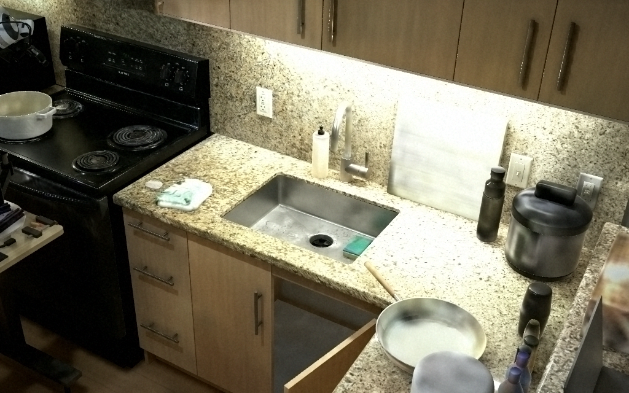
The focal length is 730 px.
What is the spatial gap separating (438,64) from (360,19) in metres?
0.268

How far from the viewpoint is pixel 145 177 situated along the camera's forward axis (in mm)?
2725

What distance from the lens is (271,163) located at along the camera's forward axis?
2.848m

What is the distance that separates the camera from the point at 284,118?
2.840 metres

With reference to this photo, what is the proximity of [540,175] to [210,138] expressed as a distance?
52.81 inches

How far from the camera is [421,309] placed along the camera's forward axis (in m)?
2.080

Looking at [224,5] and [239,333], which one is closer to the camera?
[224,5]

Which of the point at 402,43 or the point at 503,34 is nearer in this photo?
the point at 503,34

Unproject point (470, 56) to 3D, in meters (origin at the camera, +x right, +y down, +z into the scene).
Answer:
(0.432, -0.388, 2.007)

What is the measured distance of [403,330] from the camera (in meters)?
2.029

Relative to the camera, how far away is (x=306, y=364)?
9.720 ft

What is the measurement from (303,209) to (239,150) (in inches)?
14.44

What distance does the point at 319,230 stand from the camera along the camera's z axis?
2.744 m

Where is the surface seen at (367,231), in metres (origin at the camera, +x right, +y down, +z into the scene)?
(0.196, 0.129, 2.708)

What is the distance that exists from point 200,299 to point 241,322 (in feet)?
0.609

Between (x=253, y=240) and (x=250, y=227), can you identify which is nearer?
(x=253, y=240)

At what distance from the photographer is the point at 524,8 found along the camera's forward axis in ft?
6.151
